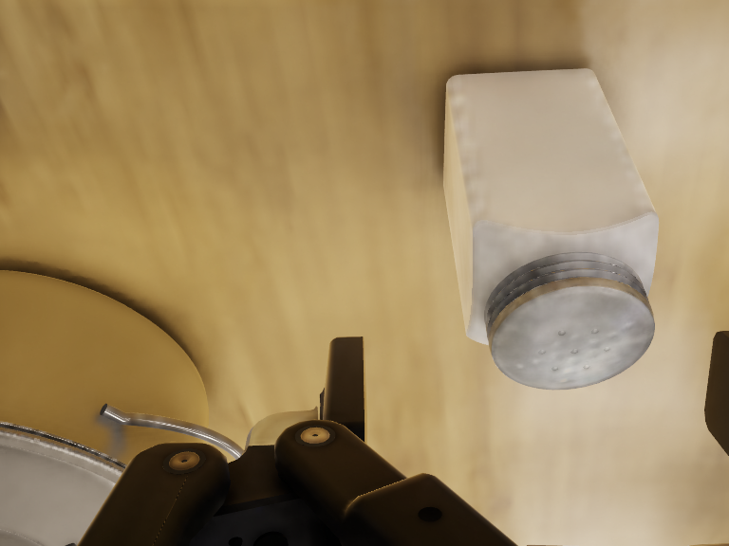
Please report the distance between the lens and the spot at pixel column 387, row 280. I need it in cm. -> The range from the camera to the spot at pixel column 387, row 280 is 23.5cm.
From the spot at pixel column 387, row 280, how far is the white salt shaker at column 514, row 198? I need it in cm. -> The actual distance between the spot at pixel column 387, row 280 and the white salt shaker at column 514, row 198 is close to 8.4cm.
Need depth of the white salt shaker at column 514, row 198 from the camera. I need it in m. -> Relative to the camera, the white salt shaker at column 514, row 198 sits at a depth of 0.156m.
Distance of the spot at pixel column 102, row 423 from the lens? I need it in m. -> Measured from the camera, the spot at pixel column 102, row 423 is 0.205m away.
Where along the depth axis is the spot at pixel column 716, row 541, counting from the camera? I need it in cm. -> The spot at pixel column 716, row 541 has a depth from the camera of 35.0cm.
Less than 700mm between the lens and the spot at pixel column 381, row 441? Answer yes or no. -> yes
